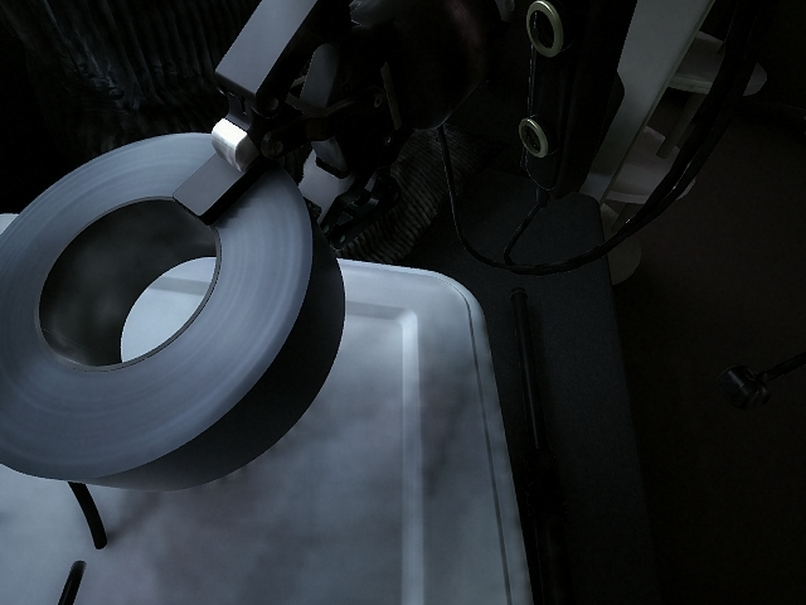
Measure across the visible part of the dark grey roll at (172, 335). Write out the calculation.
Real size ≈ 15.7 cm
Endpoints: (172, 135), (172, 491)
Apparent size = 491 − 135 = 356 px
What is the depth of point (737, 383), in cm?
34.6
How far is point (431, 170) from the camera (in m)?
0.647
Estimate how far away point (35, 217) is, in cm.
21.9
